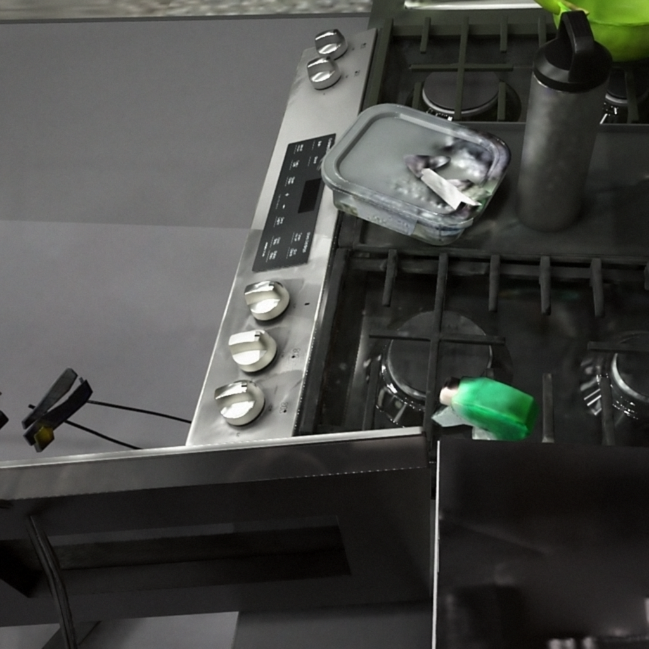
closer one? the cooktop grate at (358, 264) / the surface at (452, 7)

Closer: the cooktop grate at (358, 264)

Between the cooktop grate at (358, 264) and the surface at (172, 235), what's the distance (inches)?

It comes to 59.2 inches.

Which one is more in the foreground, the surface at (172, 235) or the surface at (359, 146)?

Should be the surface at (359, 146).

Does the clear plastic container at (468, 188) fall at a range of less than 20 inches from the camera?

no

How far back from the lens is the stove knob at (248, 344) (inches)?

Estimated at 32.2 inches.

Does the camera see the surface at (285, 372) at a greater distance than the surface at (369, 466)?

yes

Tell me the distance between the surface at (144, 331) and the stove knob at (248, 344). I need it in inches.

Looks like 51.9 inches.

